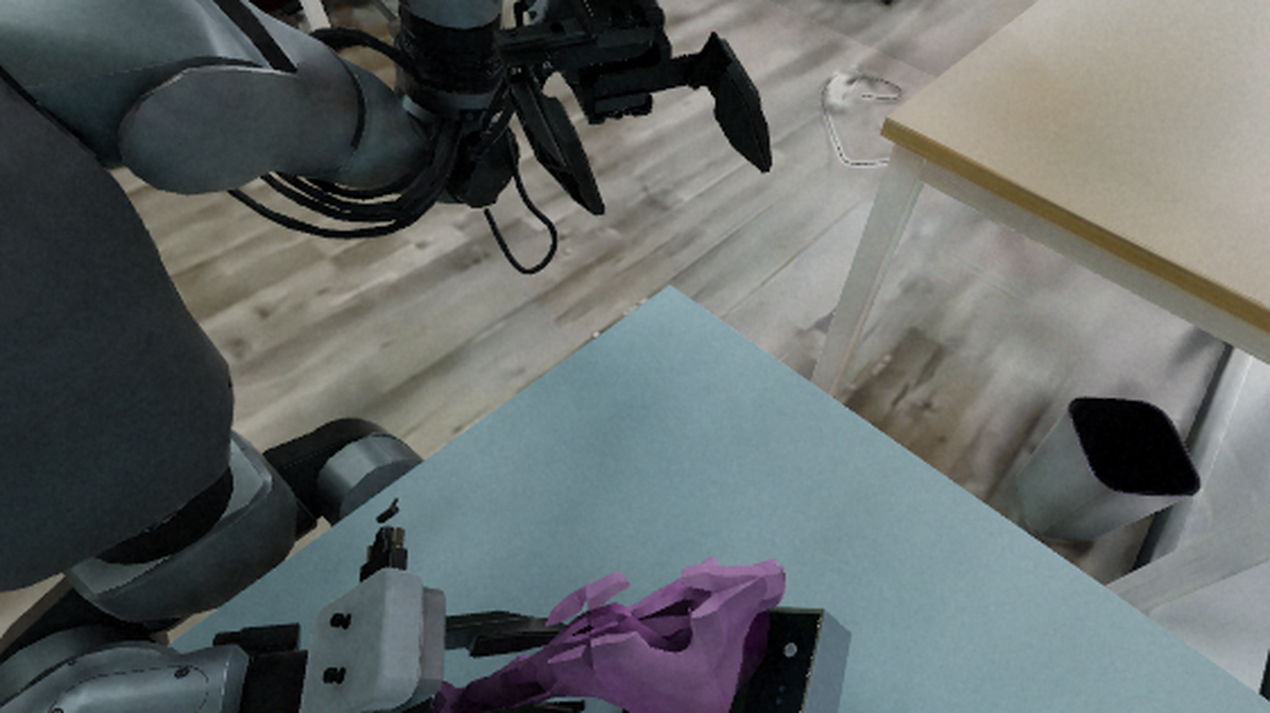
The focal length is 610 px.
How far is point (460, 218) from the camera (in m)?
1.75
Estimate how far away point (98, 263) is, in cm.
23.3
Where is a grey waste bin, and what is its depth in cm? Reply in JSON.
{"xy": [1126, 462], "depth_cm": 131.0}
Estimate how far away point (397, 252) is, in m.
1.65
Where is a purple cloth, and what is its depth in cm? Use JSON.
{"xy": [680, 641], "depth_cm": 29.3}
